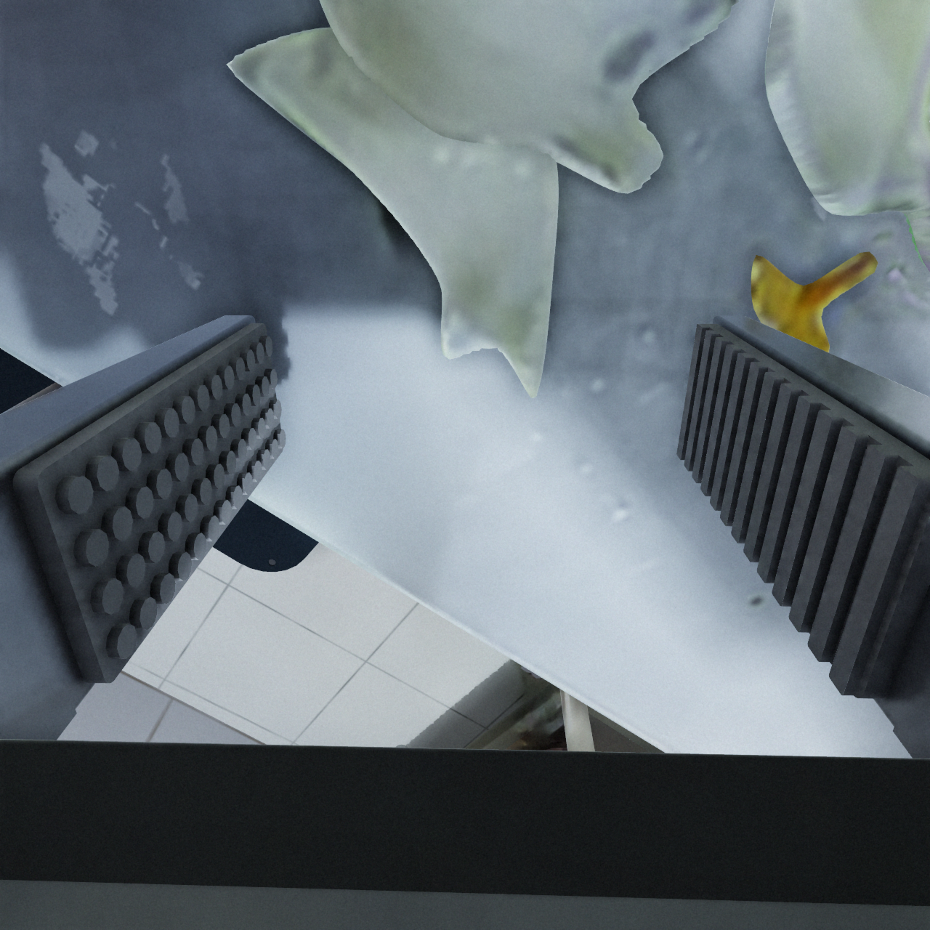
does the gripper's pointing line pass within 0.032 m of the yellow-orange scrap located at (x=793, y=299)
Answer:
no
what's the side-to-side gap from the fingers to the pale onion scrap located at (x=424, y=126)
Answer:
left by 0.009 m
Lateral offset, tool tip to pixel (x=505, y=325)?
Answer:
right by 0.004 m
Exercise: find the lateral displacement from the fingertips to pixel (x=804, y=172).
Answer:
right by 0.052 m
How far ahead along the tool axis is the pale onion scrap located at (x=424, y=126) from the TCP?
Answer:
roughly 0.006 m
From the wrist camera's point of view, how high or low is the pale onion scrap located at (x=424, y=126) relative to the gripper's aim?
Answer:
up by 0.038 m
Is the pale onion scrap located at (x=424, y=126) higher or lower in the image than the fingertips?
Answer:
higher
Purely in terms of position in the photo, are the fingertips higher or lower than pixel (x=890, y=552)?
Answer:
higher
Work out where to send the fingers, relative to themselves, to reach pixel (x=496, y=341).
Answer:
right by 0.003 m, up by 0.004 m, forward by 0.009 m
